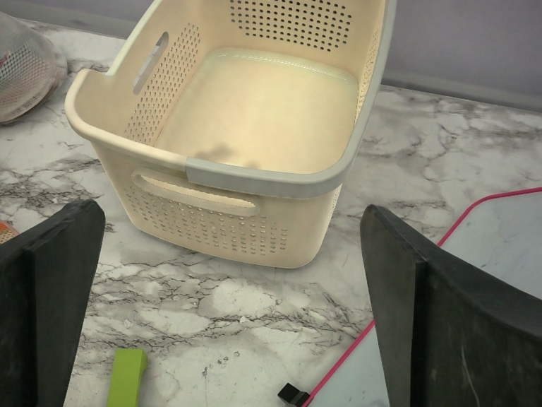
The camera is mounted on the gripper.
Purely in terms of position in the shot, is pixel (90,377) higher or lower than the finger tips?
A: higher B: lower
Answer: B
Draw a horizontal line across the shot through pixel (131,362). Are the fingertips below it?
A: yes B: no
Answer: B
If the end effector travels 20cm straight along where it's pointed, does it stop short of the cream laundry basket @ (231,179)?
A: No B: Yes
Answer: A
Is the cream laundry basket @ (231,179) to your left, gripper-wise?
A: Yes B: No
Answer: A
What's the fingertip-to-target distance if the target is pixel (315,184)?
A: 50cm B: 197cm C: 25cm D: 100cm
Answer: C
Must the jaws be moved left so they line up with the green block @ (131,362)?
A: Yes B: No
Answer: A
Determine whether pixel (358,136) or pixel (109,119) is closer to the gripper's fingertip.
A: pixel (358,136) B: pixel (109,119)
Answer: A
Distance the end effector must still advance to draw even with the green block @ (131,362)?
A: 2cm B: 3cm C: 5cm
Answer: C
